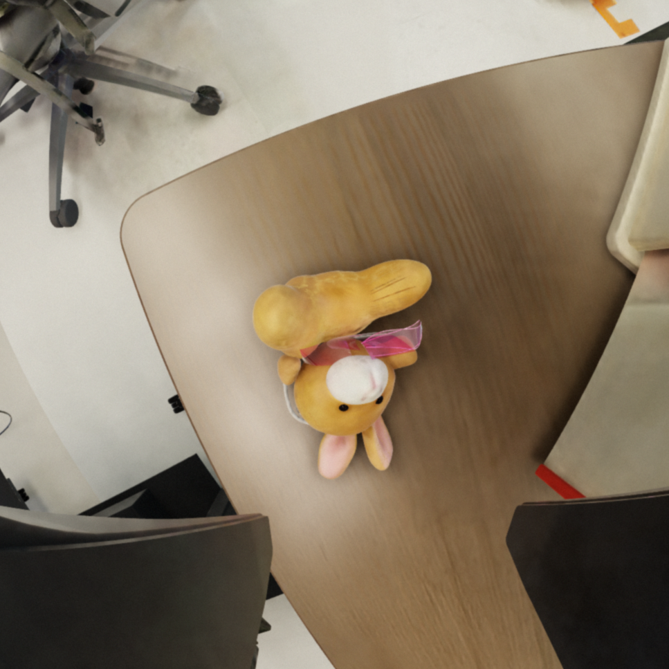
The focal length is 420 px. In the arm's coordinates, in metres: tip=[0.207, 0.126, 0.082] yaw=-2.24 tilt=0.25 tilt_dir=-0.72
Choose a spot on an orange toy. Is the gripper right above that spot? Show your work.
Orange toy: at (290, 313)
Where the gripper would land: (366, 428)
Gap right in the picture ≈ -0.025 m
Gap up in the picture ≈ 0.043 m
Picture right, in the arm's axes = (cos(yaw), sin(yaw)) = (cos(-2.24), sin(-2.24)) = (-0.620, -0.784)
Picture up, in the arm's axes = (-sin(yaw), cos(yaw)) = (0.784, -0.620)
Move = gap right * picture right + gap up * picture up = -0.025 * (-0.620, -0.784) + 0.043 * (0.784, -0.620) = (0.049, -0.007) m
Goal = tip + move = (0.207, 0.126) + (0.049, -0.007) = (0.256, 0.119) m
Length of the move = sqrt(0.049^2 + (-0.007)^2) = 0.049 m
Lined up (within 0.02 m)? 0.049 >= 0.02, so no
